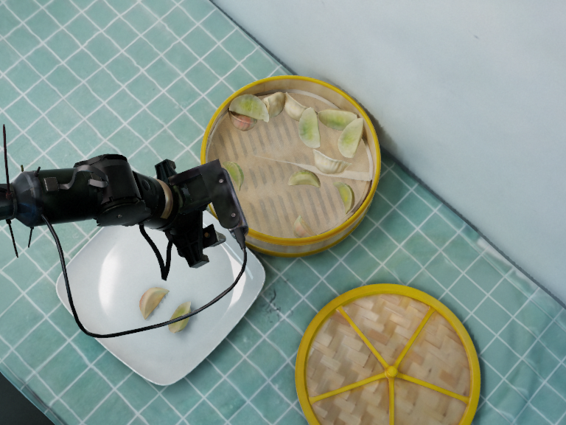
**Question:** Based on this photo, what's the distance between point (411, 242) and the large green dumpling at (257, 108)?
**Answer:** Roughly 0.30 m

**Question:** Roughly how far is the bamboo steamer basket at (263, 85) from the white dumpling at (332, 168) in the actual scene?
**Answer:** Roughly 0.16 m

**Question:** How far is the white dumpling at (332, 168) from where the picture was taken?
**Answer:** Roughly 1.21 m

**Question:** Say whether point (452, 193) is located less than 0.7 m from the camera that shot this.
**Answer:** No

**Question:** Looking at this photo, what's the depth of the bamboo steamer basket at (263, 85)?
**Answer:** Roughly 1.24 m

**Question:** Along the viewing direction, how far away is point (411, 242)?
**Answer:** Roughly 1.23 m

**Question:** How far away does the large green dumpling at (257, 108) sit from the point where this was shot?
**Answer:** Roughly 1.23 m

